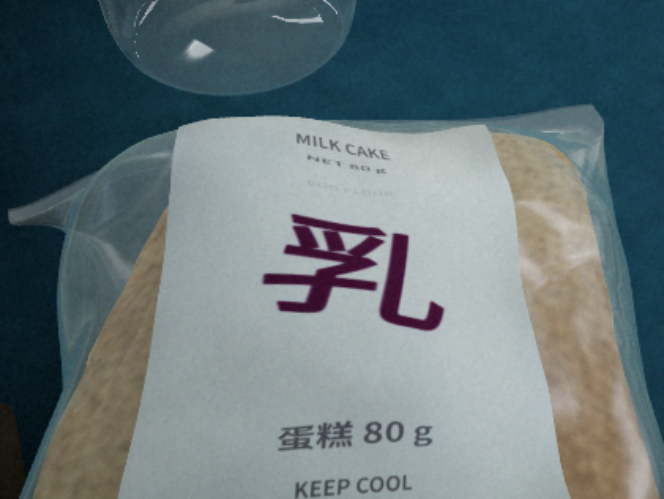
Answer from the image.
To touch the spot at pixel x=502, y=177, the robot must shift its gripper 2.0 cm to the right, 3.0 cm up and 2.2 cm forward.
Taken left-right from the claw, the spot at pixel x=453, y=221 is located 1.2 cm to the right.
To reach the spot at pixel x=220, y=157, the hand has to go left.
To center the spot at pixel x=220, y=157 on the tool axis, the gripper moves 2.0 cm to the left and 3.4 cm up.
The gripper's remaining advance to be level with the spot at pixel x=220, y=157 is 1.7 cm.
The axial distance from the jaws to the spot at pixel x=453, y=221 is 1.1 cm.
